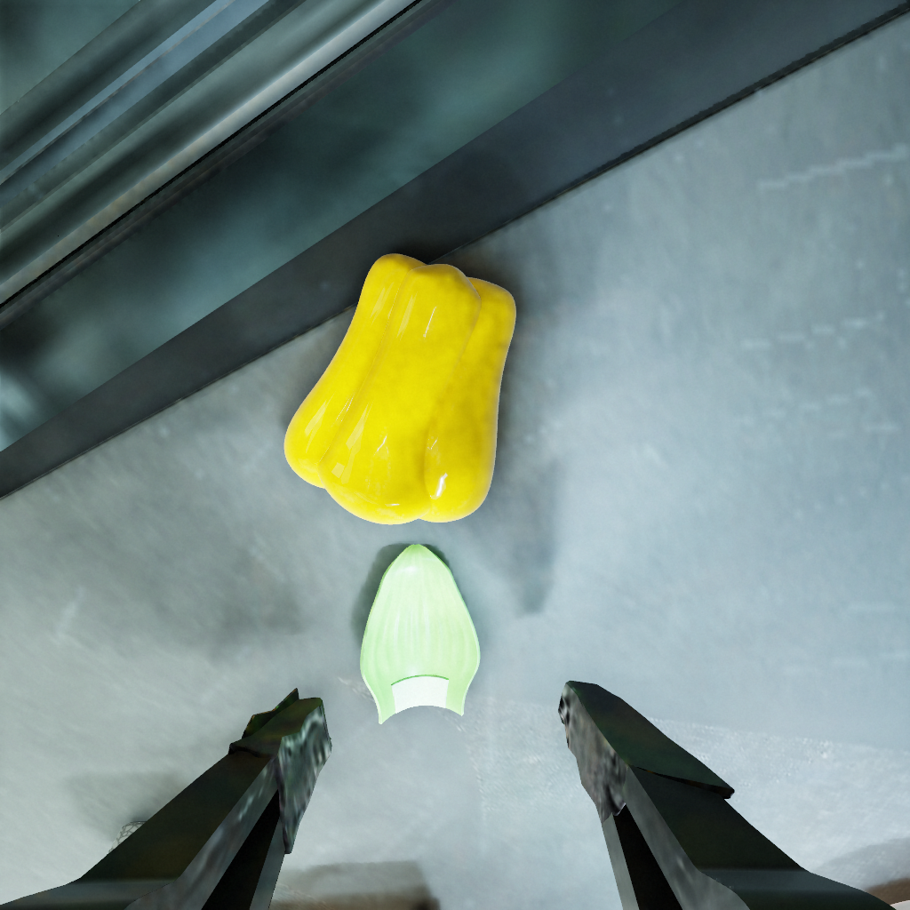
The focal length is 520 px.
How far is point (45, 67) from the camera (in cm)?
10.1
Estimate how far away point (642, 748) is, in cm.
10.3
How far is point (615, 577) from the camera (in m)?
0.146
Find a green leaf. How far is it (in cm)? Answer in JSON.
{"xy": [411, 648], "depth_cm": 15.0}
